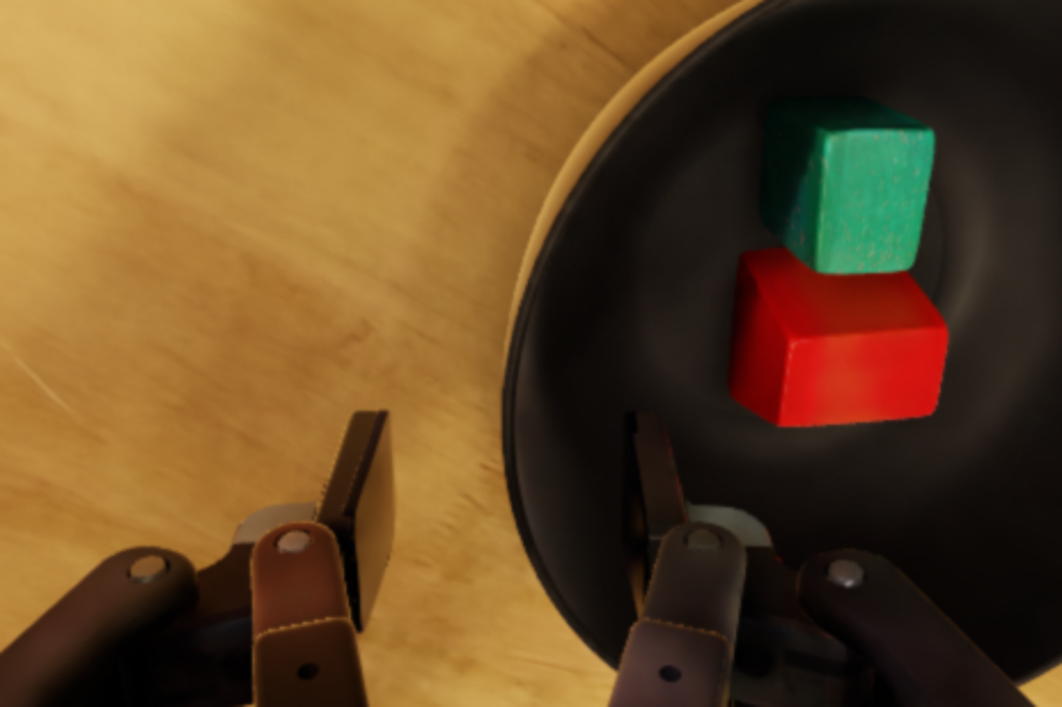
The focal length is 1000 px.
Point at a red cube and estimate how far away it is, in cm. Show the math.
Pixel: (824, 340)
Edges: (732, 332), (946, 352)
Apparent span = √((946 - 732)² + (352 - 332)²) = 215 px
True span ≈ 5.0 cm
Distance = focal length · true span / apparent span = 1000 · 5.0 / 215 = 23.3 cm
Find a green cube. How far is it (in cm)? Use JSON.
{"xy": [856, 182], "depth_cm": 21.1}
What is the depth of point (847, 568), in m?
0.13
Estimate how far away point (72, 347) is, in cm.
22.8
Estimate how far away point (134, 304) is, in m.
0.23
